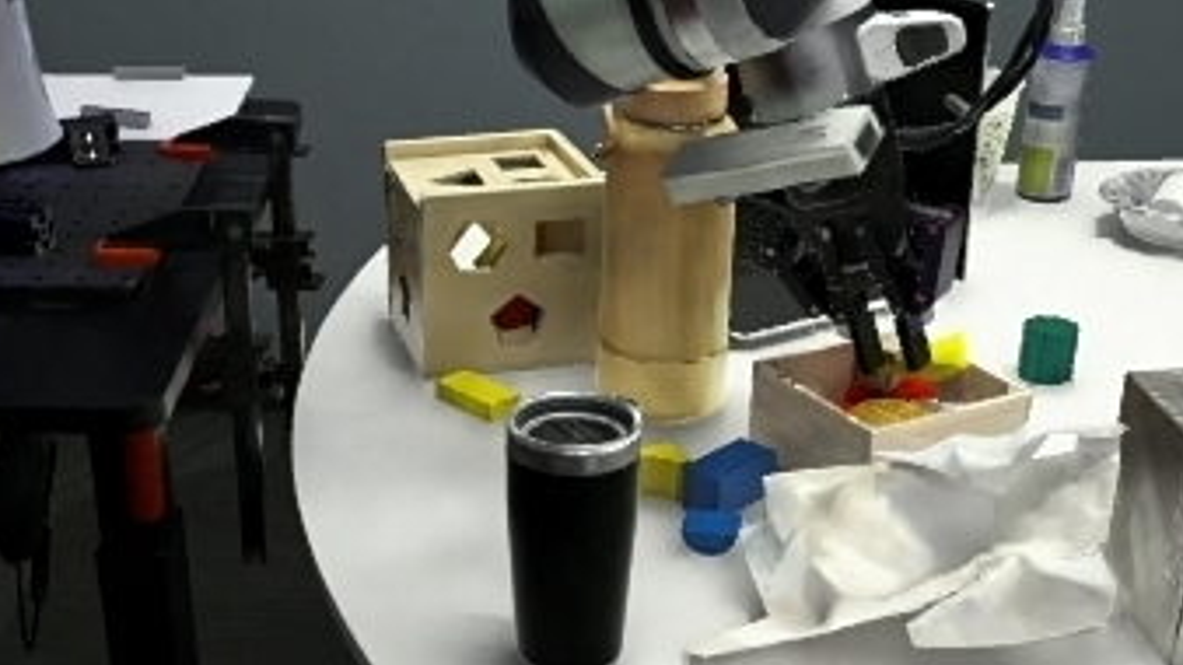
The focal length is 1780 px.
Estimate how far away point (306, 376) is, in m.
1.345
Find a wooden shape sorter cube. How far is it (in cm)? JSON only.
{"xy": [547, 271], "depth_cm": 131.1}
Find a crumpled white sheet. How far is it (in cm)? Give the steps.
Pixel: (964, 519)
Edges: (742, 545), (1108, 531)
Size in the image = sqrt((1108 - 742)**2 + (545 - 531)**2) = 366 px
Real size ~ 20.0 cm
Distance from the camera = focal length * real size / size in the image = 1780 * 20.0 / 366 = 97.3 cm
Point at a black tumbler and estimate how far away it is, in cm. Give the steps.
Pixel: (582, 624)
Edges: (511, 554), (633, 554)
Size in the image = 633 - 511 = 122 px
Real size ~ 6.5 cm
Distance from the camera = focal length * real size / size in the image = 1780 * 6.5 / 122 = 94.8 cm
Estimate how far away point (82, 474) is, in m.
2.867
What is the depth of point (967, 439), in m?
0.999
